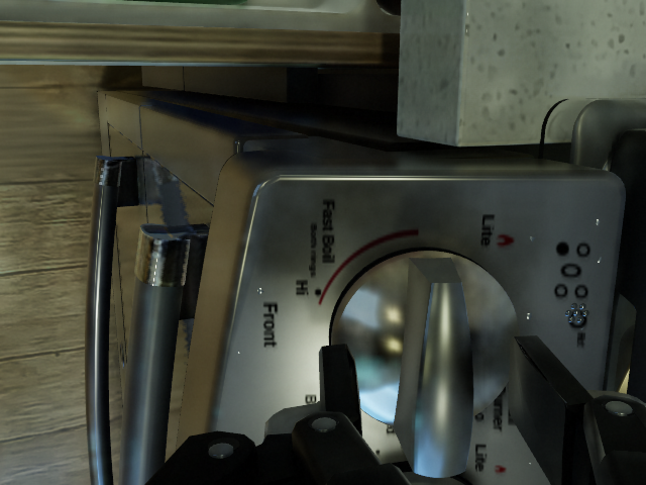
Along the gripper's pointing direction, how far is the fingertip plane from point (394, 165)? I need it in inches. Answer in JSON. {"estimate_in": 1.5}
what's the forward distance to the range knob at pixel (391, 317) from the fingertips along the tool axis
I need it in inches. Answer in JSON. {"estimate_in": 0.4}
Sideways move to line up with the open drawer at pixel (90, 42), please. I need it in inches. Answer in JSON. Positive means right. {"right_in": -4.0}
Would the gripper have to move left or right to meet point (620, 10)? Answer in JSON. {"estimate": "right"}
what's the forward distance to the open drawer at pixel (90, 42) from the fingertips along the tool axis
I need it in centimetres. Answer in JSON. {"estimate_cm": 7.4}
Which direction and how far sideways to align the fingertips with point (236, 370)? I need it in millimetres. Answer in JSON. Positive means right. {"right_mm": -51}
